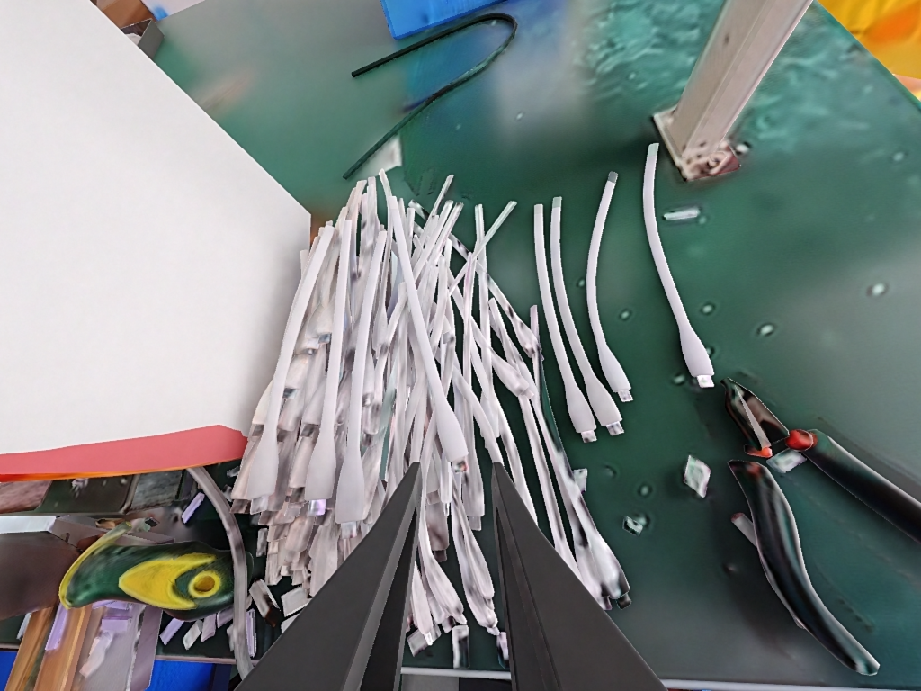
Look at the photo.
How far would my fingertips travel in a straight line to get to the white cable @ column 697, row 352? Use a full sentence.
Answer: Measured from the fingertips, the white cable @ column 697, row 352 is 166 mm away.
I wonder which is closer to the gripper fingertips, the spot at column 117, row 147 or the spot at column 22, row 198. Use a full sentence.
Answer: Of the spot at column 117, row 147 and the spot at column 22, row 198, the one closer to the gripper's fingertips is the spot at column 22, row 198.
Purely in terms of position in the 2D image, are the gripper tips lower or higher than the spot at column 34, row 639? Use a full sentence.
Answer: The gripper tips are higher in the 2D image.
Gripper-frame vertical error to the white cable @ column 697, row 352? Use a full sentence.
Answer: The up/down offset of the white cable @ column 697, row 352 from the tool axis, in the tool frame, is 13 mm up.
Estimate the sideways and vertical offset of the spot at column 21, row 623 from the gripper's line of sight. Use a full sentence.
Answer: Relative to where the gripper currently aims, the spot at column 21, row 623 lies 339 mm left and 192 mm down.
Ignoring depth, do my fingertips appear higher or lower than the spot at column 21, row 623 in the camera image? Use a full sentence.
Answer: The fingertips are higher in the camera image.
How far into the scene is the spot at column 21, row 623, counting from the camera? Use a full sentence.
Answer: From where the picture was taken, the spot at column 21, row 623 is about 207 mm away.
